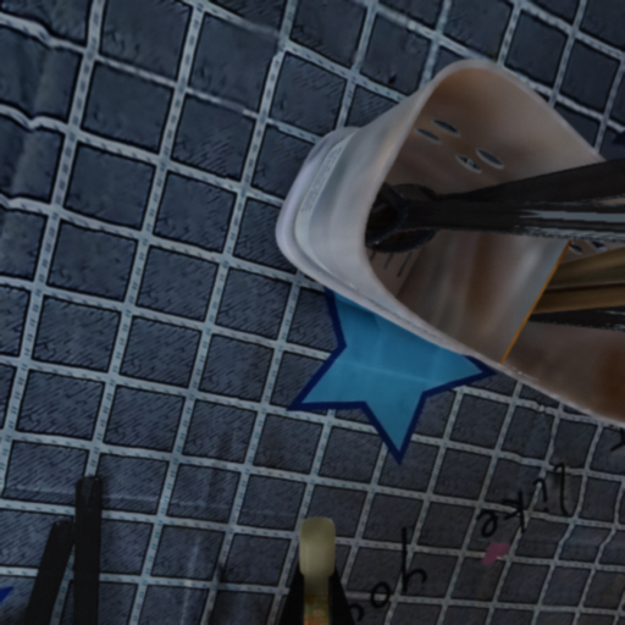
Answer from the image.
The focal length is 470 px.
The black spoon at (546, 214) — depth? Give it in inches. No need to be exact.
About 7 in.
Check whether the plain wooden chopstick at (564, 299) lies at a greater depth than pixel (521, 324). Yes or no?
Yes.
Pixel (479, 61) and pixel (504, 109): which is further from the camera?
Pixel (504, 109).
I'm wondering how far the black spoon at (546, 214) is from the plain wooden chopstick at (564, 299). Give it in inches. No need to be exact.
About 2 in.
